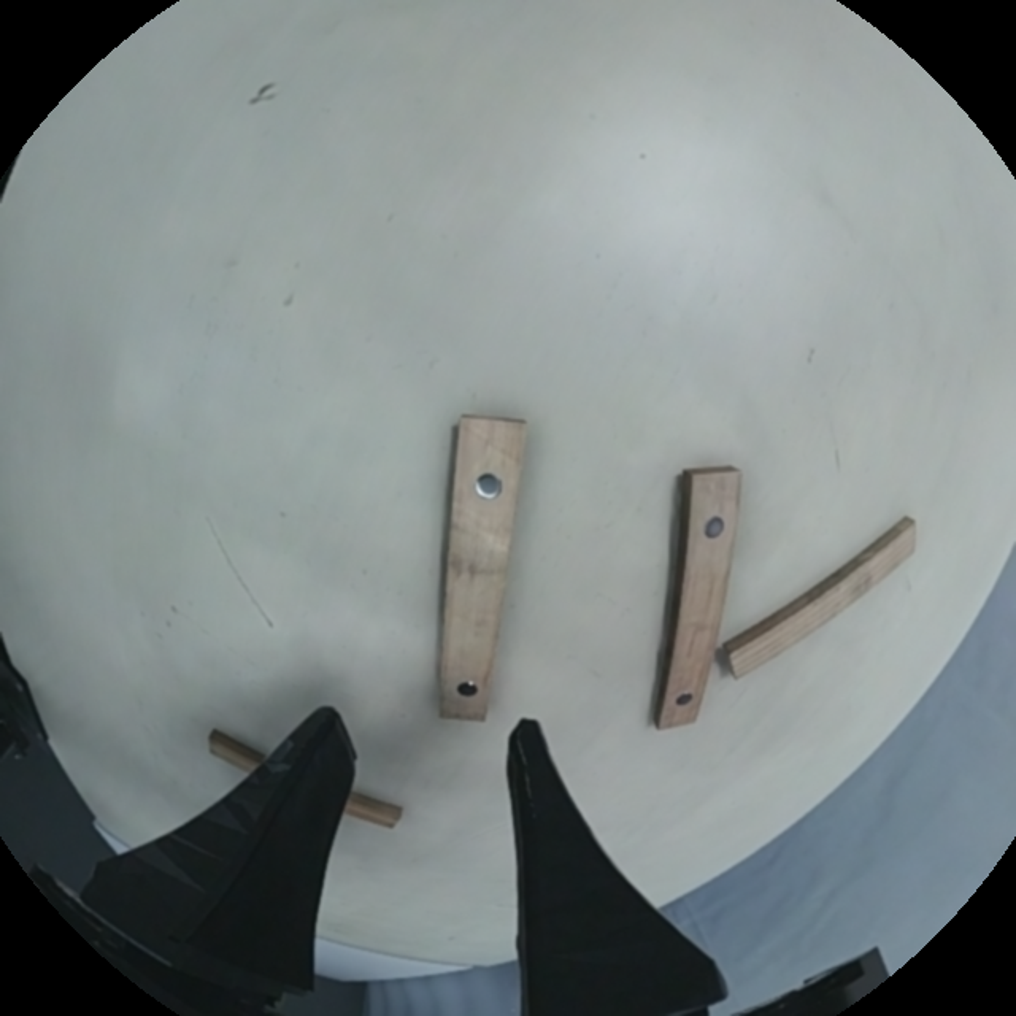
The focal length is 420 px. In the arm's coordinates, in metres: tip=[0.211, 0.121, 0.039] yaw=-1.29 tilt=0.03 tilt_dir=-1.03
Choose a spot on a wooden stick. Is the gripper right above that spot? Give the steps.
Wooden stick: at (483, 583)
Where the gripper would land: (443, 645)
Error right in the picture ≈ 0.014 m
Error up in the picture ≈ 0.023 m
Picture right, in the arm's axes = (cos(yaw), sin(yaw)) = (cos(-1.29), sin(-1.29)) = (0.277, -0.961)
Picture up, in the arm's axes = (-sin(yaw), cos(yaw)) = (0.961, 0.277)
Move = error right * picture right + error up * picture up = 0.014 * (0.277, -0.961) + 0.023 * (0.961, 0.277) = (0.026, -0.007) m
Goal = tip + move = (0.211, 0.121) + (0.026, -0.007) = (0.237, 0.114) m
Length of the move = sqrt(0.026^2 + (-0.007)^2) = 0.027 m
Lined up (within 0.02 m)? 0.027 >= 0.02, so no
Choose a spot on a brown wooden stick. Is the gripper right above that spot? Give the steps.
Brown wooden stick: at (242, 761)
Where the gripper would land: (443, 645)
Error right in the picture ≈ -0.117 m
Error up in the picture ≈ -0.091 m
Picture right, in the arm's axes = (cos(yaw), sin(yaw)) = (cos(-1.29), sin(-1.29)) = (0.277, -0.961)
Picture up, in the arm's axes = (-sin(yaw), cos(yaw)) = (0.961, 0.277)
Move = error right * picture right + error up * picture up = -0.117 * (0.277, -0.961) + (-0.091) * (0.961, 0.277) = (-0.120, 0.087) m
Goal = tip + move = (0.211, 0.121) + (-0.120, 0.087) = (0.091, 0.208) m
Length of the move = sqrt((-0.120)^2 + 0.087^2) = 0.148 m
Lined up (within 0.02 m)? 0.148 >= 0.02, so no
